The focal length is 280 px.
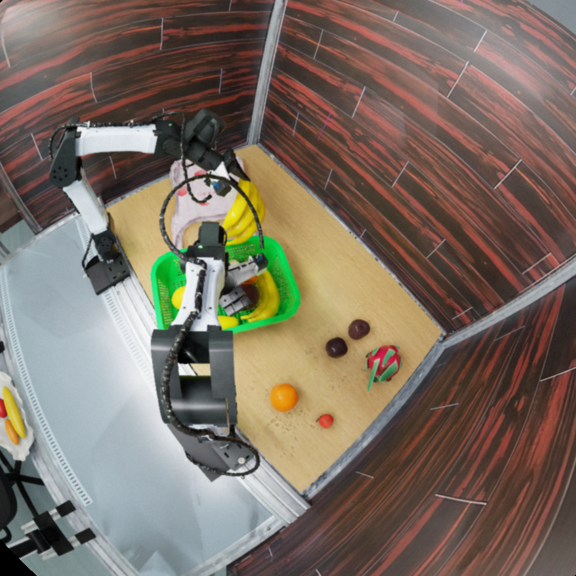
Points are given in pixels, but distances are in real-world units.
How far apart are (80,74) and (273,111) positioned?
2.502 ft

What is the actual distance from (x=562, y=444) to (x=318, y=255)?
842 mm

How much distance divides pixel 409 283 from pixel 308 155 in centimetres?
61.3

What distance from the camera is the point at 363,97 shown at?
65.8 centimetres

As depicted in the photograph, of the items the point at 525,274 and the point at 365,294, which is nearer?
the point at 525,274

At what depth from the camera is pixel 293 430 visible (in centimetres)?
67.2

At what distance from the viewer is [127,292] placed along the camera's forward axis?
746 millimetres

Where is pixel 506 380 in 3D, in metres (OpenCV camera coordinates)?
(0.421, 0.191, 0.408)

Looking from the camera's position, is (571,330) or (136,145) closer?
(571,330)

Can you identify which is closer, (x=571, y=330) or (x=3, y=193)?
(x=571, y=330)

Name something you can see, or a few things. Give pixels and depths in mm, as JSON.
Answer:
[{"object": "orange fruit", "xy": [285, 400], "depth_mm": 638}, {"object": "red dragon fruit", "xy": [380, 369], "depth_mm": 693}]

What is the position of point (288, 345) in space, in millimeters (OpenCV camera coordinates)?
(2, 161, 777)

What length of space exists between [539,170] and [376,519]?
0.79 m

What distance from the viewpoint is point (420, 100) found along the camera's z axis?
1.767ft

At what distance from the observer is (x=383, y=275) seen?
0.95 m

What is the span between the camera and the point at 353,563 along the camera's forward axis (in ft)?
0.94

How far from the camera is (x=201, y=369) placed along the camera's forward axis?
701 mm

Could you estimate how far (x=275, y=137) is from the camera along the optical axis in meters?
1.08
